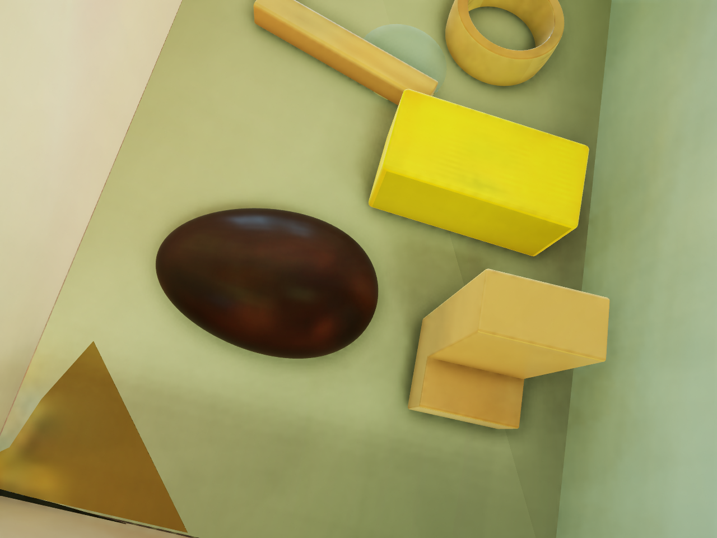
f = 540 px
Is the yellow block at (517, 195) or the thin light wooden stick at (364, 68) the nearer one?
The yellow block
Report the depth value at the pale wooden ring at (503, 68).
0.194 m
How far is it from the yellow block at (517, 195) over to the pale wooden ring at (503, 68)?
0.061 m
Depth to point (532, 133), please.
0.166 m
